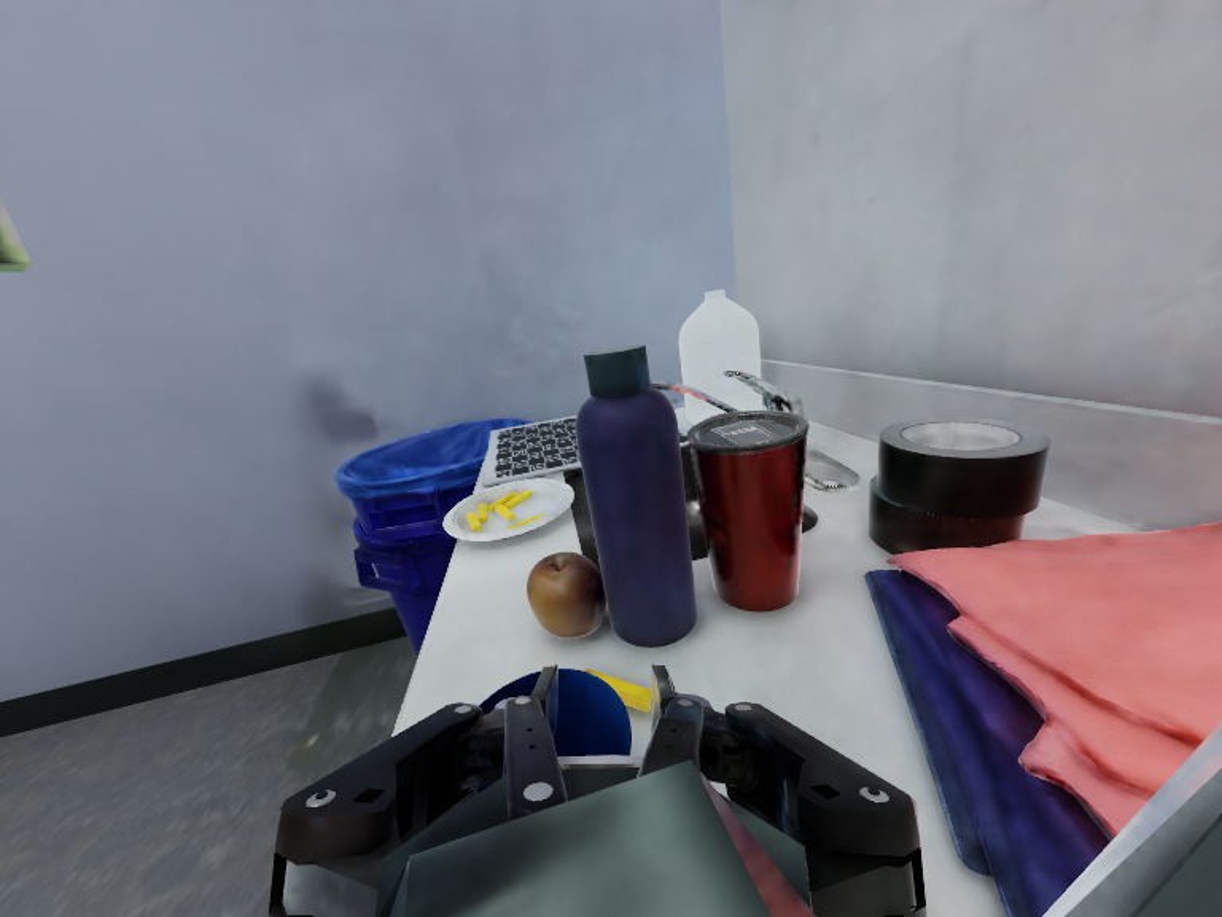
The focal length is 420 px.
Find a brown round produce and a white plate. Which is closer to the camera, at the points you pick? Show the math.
Brown round produce: pixel (560, 602), depth: about 32.7 cm
White plate: pixel (546, 492), depth: about 64.3 cm
Comparison: 32.7 < 64.3
Answer: brown round produce
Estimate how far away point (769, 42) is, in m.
0.716
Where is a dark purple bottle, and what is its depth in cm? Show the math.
Location: (642, 538)
Opposite edges: (616, 347), (654, 647)
Apparent span = sqrt((654 - 616)^2 + (647 - 347)^2) = 302 px
True span: about 22.2 cm
Distance = focal length * true span / apparent span = 420 * 22.2 / 302 = 30.9 cm
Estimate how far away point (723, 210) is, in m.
1.509
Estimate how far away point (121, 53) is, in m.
1.120
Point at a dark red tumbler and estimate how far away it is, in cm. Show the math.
Location: (762, 484)
Opposite edges: (703, 529), (801, 520)
Apparent span = sqrt((801 - 703)^2 + (529 - 520)^2) = 98 px
True span: about 7.4 cm
Distance = focal length * true span / apparent span = 420 * 7.4 / 98 = 31.7 cm
